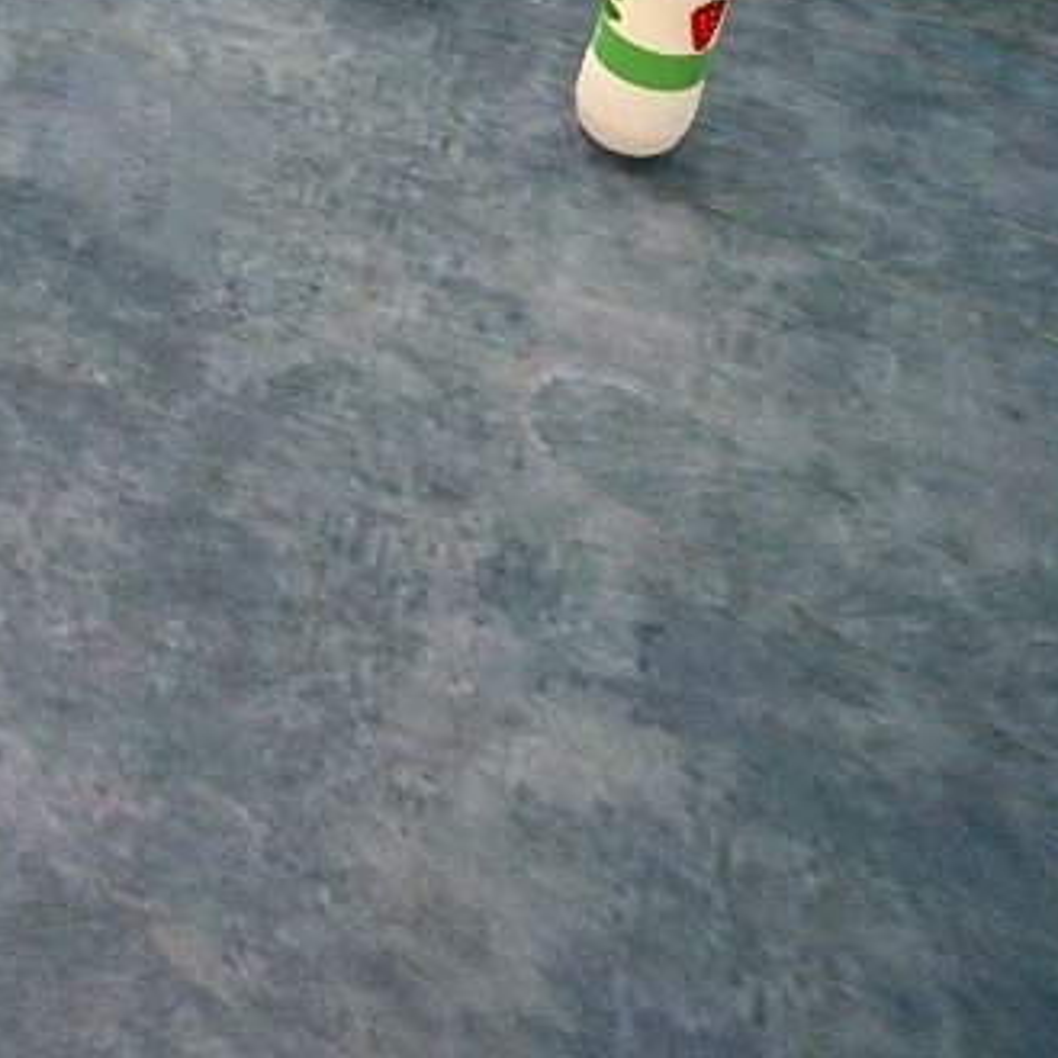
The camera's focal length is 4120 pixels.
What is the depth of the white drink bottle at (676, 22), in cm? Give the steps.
Actual size ≈ 3.5 cm
Opposite edges: (605, 0), (717, 35)
Size in pixels = √((717 - 605)² + (35 - 0)²) = 117 px
Distance from the camera = focal length × actual size / size in pixels = 4120 × 3.5 / 117 = 123.2 cm
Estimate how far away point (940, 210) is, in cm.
125.9
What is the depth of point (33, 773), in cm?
100.7
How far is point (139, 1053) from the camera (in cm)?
94.7
